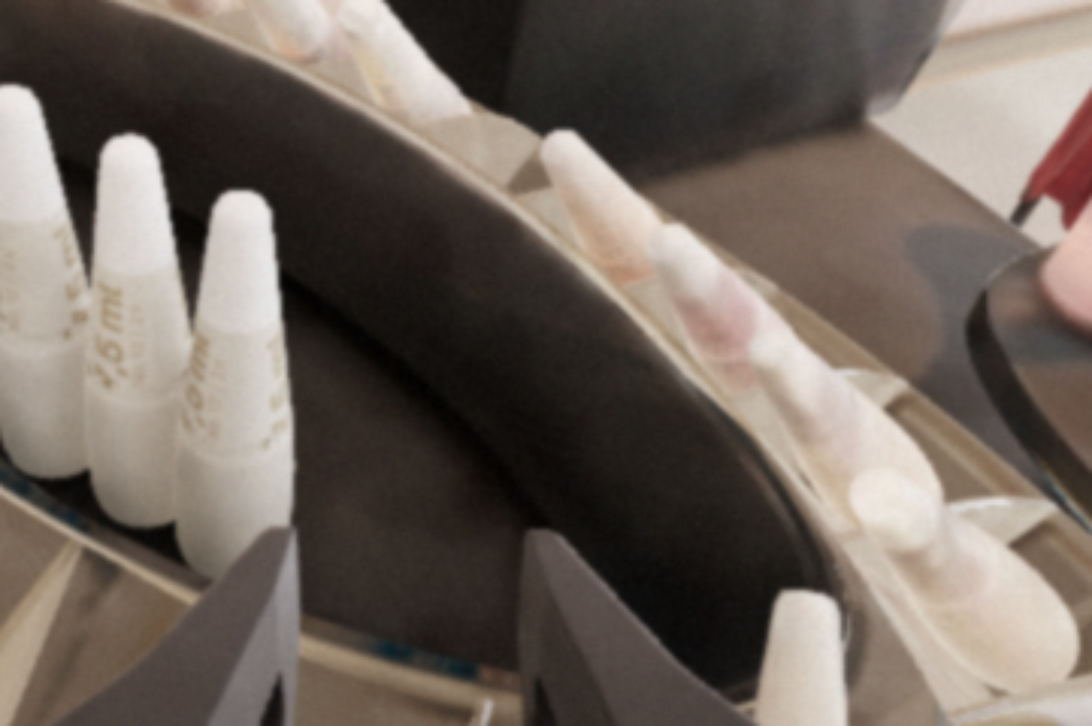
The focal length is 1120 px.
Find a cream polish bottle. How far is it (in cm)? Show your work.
Position in the image: (948, 555)
Endpoints: (921, 616), (997, 540)
Size in pixels = √((997 − 921)² + (616 − 540)²) = 107 px
Actual size ≈ 1.9 cm
Depth = focal length × actual size / size in pixels = 1120 × 1.9 / 107 = 19.9 cm
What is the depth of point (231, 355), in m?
0.181
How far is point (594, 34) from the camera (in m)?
0.690
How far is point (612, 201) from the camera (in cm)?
24.7
